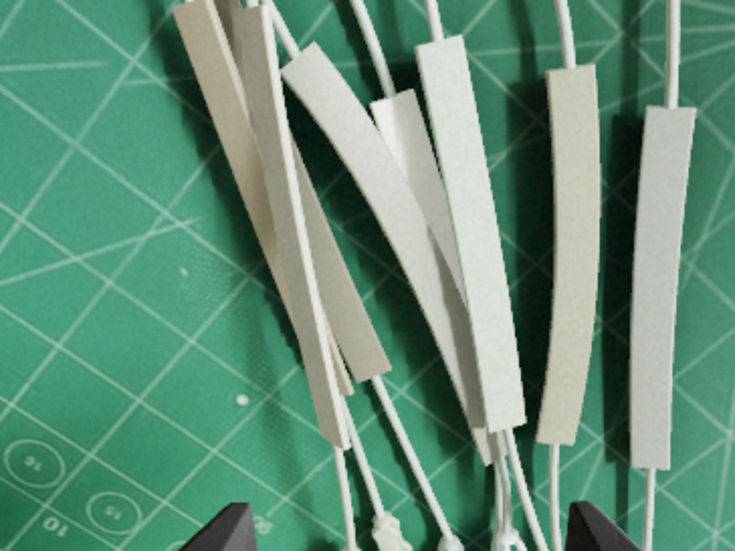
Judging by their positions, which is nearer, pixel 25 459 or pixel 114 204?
pixel 114 204

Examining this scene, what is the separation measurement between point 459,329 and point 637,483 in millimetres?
76

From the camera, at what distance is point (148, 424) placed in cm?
21.3

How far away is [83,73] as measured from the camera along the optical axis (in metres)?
0.172

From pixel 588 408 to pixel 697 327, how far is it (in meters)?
0.036

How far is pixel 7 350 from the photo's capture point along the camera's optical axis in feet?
0.674

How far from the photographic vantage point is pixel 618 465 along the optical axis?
20.9cm

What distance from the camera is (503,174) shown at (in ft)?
0.576

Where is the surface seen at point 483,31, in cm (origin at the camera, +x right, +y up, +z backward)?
(2.5, 5.3, -16.2)

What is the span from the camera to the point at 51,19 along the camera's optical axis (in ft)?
0.549

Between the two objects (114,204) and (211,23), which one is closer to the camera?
(211,23)

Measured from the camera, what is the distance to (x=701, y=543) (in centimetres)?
22.0

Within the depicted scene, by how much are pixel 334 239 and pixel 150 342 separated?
0.195ft

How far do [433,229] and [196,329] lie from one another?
0.068 m

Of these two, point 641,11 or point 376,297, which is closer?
point 641,11

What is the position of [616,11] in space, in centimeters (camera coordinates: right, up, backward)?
(5.3, 5.6, -15.9)

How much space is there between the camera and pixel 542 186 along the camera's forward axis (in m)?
0.176
